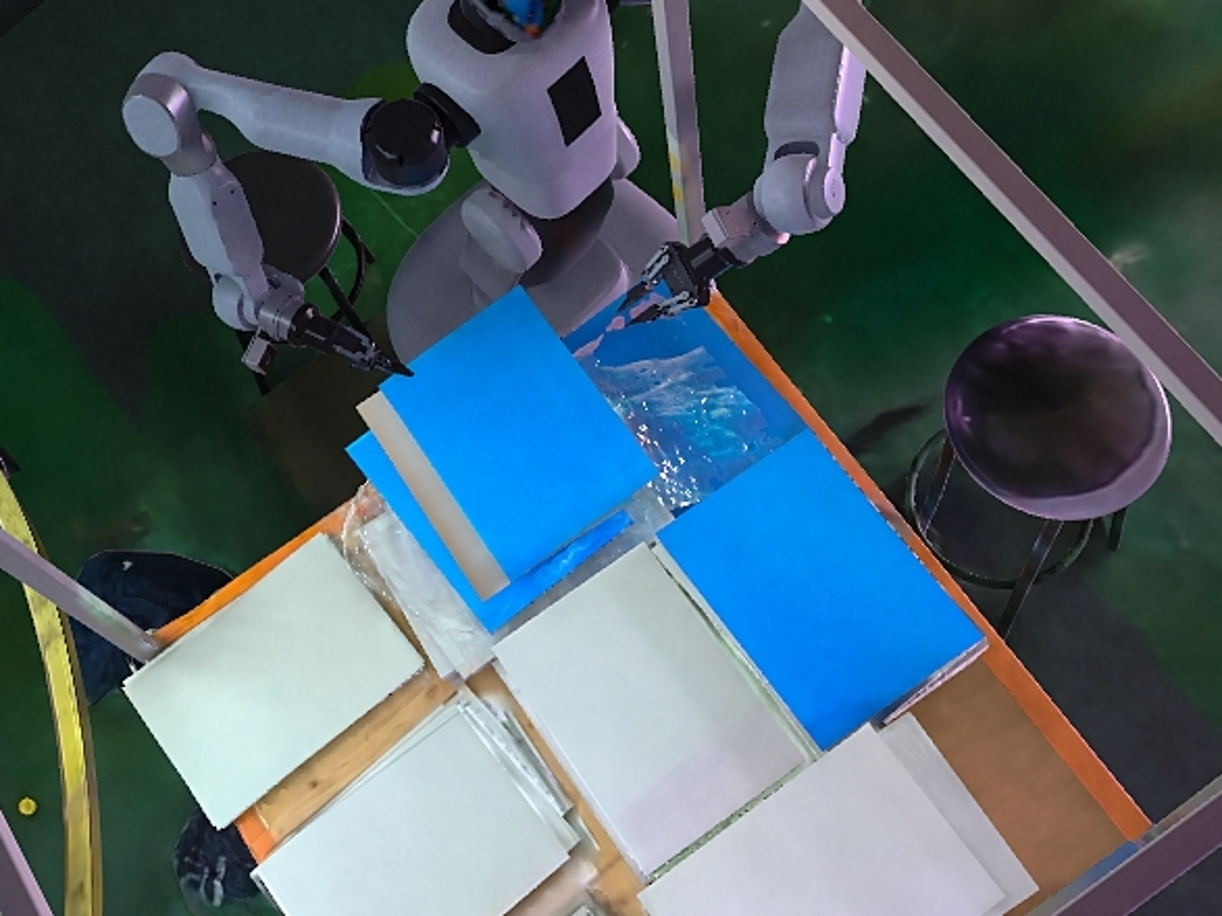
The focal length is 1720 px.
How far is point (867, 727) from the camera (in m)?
2.138
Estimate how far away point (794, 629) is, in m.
2.217
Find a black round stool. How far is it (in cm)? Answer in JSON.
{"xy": [1093, 442], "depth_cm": 250.5}
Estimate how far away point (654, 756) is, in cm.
220.4
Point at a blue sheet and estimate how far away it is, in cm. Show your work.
Position in the image: (531, 488)
Edge pixels: (445, 336), (586, 528)
Apparent size = sqrt((586 - 445)^2 + (528 - 336)^2) = 238 px
Actual size: about 35.3 cm
Depth = focal length * actual size / apparent size = 1720 * 35.3 / 238 = 255.1 cm
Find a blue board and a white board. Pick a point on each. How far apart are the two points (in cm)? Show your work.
Blue board: pixel (794, 594), depth: about 223.6 cm
White board: pixel (265, 708), depth: about 239.8 cm
Offset across the image: about 73.2 cm
Depth offset = 239.8 - 223.6 = 16.2 cm
Straight-line distance = sqrt(offset across the image^2 + depth offset^2) = sqrt(73.2^2 + 16.2^2) = 75.0 cm
